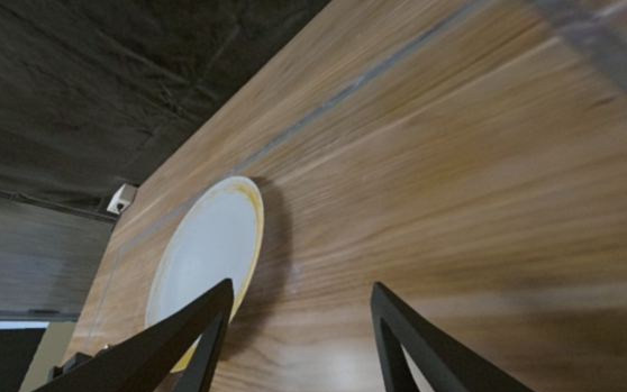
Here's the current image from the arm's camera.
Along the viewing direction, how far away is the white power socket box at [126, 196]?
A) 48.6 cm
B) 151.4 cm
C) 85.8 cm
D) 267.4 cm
C)
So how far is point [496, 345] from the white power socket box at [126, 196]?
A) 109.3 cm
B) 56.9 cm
A)
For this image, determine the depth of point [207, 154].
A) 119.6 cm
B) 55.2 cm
B)
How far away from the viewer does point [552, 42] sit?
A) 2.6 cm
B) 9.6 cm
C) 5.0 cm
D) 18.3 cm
D)
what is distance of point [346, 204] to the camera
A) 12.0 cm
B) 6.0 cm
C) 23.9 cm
C)
